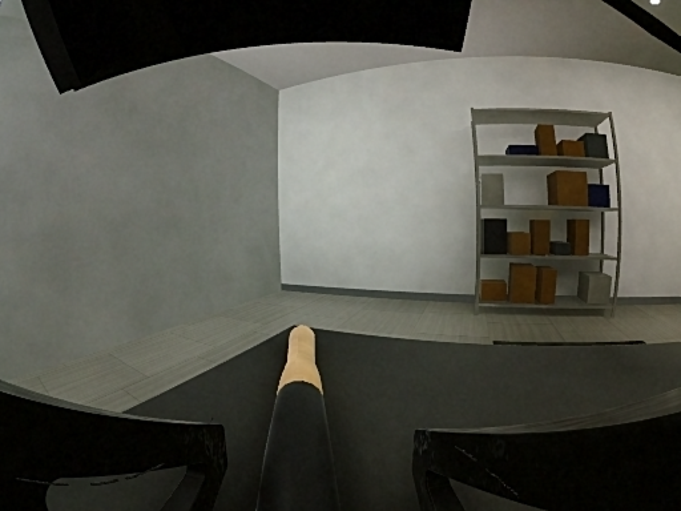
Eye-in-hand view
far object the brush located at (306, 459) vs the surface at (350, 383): The surface at (350, 383)
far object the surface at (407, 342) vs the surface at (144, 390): The surface at (144, 390)
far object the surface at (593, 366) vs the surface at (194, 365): The surface at (194, 365)
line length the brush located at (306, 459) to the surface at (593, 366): 16.3 cm
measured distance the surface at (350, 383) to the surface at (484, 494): 8.8 cm
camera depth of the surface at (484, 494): 6.6 cm
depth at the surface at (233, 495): 7.0 cm
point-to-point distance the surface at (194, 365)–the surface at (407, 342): 190.2 cm
